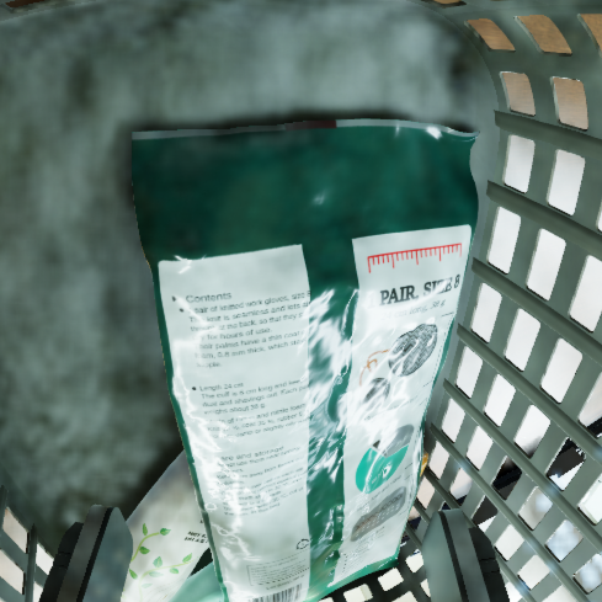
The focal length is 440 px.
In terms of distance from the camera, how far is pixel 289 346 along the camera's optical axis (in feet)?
0.507

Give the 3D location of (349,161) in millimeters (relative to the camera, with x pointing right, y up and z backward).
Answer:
(17, 48, -148)

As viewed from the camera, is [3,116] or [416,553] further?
[416,553]

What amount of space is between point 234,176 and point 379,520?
20.8 centimetres

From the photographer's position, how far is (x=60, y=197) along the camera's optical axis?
0.413 ft

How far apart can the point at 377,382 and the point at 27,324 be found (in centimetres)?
14.5

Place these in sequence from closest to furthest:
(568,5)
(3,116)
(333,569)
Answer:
(568,5)
(3,116)
(333,569)

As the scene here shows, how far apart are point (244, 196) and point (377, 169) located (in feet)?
0.169

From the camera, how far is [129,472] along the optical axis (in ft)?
0.654

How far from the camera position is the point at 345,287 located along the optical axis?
0.154 metres

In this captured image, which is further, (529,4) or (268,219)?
(268,219)

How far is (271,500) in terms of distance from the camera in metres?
0.183

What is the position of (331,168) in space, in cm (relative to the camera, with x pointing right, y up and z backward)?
(1.0, 4.5, -14.5)

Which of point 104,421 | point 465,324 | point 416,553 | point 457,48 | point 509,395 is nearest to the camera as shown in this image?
point 457,48

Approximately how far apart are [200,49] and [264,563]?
224 millimetres

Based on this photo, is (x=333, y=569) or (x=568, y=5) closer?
(x=568, y=5)

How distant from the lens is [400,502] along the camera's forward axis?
0.795 feet

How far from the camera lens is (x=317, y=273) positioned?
14.9cm

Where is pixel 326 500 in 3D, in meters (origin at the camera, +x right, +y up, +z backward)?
(0.013, -0.097, -0.200)

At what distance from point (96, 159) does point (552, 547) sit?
19.22 inches

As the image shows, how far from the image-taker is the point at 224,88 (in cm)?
12.8

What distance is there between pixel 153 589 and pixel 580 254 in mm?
251

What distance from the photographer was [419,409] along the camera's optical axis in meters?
0.217
